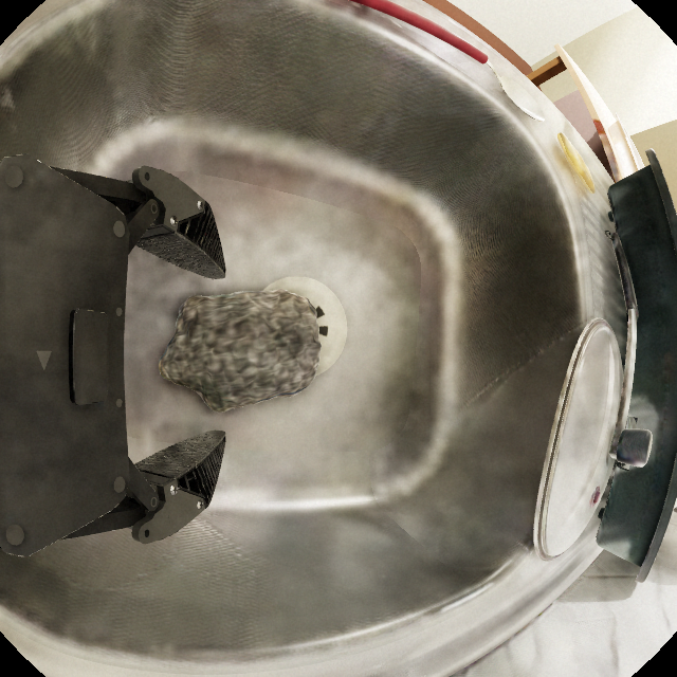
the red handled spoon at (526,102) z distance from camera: 172 mm
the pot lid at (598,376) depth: 168 mm
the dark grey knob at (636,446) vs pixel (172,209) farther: The dark grey knob at (636,446)
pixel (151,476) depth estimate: 104 mm
